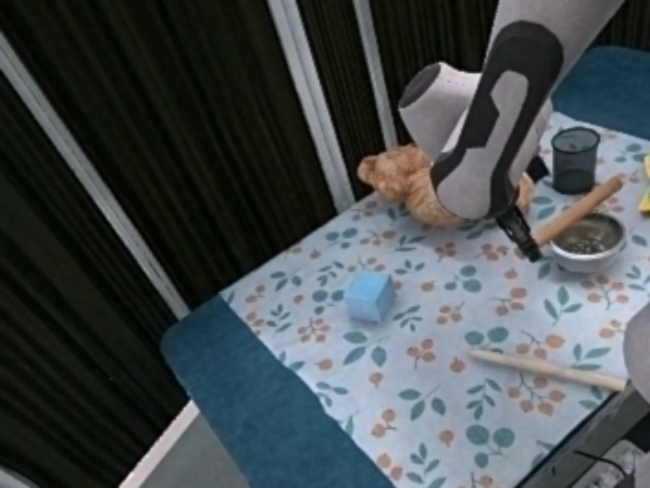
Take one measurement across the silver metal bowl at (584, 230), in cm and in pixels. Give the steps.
True size ≈ 12.8 cm
Edges: (561, 265), (622, 221)
Size in the image = √((622 − 561)² + (265 − 221)²) = 75 px
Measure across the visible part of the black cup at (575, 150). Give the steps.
True size ≈ 13.5 cm
Edges: (575, 126), (575, 194)
Size in the image = 194 − 126 = 68 px
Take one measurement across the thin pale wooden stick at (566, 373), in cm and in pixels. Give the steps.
True size ≈ 23.2 cm
Edges: (470, 352), (625, 386)
Size in the image = √((625 − 470)² + (386 − 352)²) = 159 px
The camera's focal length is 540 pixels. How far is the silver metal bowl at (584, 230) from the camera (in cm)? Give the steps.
Depth = focal length × true size ÷ size in the image = 540 × 12.8 ÷ 75 = 92.2 cm
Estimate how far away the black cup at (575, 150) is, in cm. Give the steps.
Depth = focal length × true size ÷ size in the image = 540 × 13.5 ÷ 68 = 107.2 cm
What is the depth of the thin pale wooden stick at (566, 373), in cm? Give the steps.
Depth = focal length × true size ÷ size in the image = 540 × 23.2 ÷ 159 = 78.8 cm
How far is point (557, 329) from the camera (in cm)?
88.7
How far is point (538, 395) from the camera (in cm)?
81.4
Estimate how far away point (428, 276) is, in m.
1.042
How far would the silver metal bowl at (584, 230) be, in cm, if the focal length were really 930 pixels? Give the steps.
Depth = focal length × true size ÷ size in the image = 930 × 12.8 ÷ 75 = 158.7 cm
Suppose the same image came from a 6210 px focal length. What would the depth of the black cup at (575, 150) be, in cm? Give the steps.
Depth = focal length × true size ÷ size in the image = 6210 × 13.5 ÷ 68 = 1232.9 cm
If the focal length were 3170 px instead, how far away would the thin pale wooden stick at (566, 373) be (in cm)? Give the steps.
Depth = focal length × true size ÷ size in the image = 3170 × 23.2 ÷ 159 = 462.5 cm
